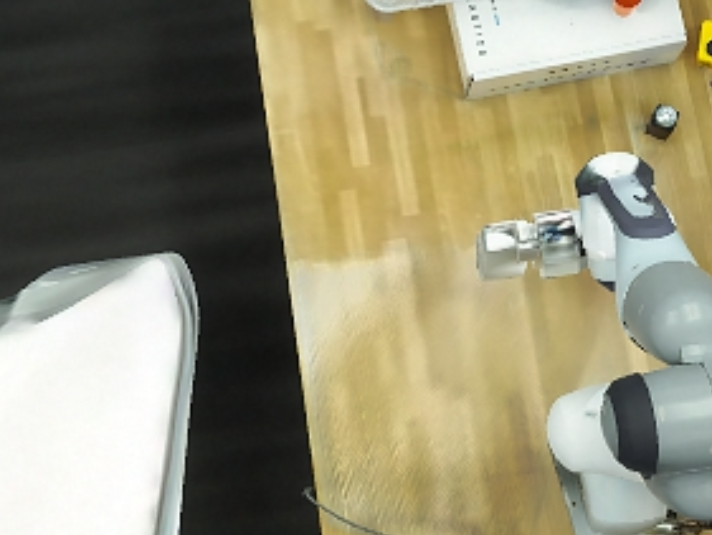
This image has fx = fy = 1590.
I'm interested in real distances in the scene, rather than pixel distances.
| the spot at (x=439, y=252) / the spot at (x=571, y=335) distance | 23 cm. |
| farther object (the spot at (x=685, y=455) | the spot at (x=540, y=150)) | The spot at (x=540, y=150). |
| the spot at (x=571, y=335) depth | 240 cm. |
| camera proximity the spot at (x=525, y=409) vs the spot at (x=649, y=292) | The spot at (x=649, y=292). |
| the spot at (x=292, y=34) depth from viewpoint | 248 cm. |
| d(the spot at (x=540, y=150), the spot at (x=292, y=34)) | 43 cm. |
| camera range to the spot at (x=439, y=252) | 242 cm. |
